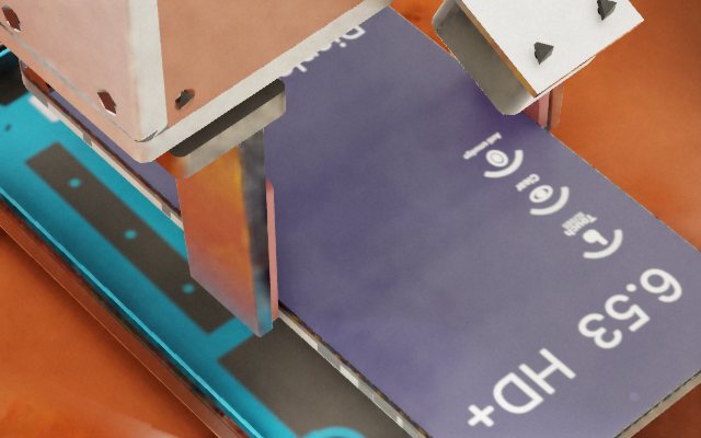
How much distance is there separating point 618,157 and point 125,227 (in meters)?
0.12

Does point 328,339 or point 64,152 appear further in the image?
point 64,152

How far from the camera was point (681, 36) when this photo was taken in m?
0.63

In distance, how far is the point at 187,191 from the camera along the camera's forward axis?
1.693ft

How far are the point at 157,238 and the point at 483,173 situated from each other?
7.9 centimetres

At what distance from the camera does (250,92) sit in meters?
0.46

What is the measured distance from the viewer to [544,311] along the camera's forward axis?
531 millimetres

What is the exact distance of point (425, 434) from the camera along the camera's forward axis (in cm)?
51.1

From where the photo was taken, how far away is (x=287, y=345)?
56.5 cm

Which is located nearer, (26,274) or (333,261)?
(333,261)

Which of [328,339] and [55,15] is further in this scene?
[328,339]

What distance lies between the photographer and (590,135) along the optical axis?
610mm

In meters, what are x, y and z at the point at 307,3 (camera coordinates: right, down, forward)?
(-0.008, -0.037, 0.452)

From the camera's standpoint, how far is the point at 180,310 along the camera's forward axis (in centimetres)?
57.1

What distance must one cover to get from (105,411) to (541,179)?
10.6cm

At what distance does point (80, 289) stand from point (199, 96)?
13.2cm

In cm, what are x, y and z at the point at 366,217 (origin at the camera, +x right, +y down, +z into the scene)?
(0.3, 0.0, 54.6)

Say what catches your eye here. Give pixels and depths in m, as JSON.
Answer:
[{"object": "phone bumper case", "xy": [146, 353], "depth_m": 0.557}]
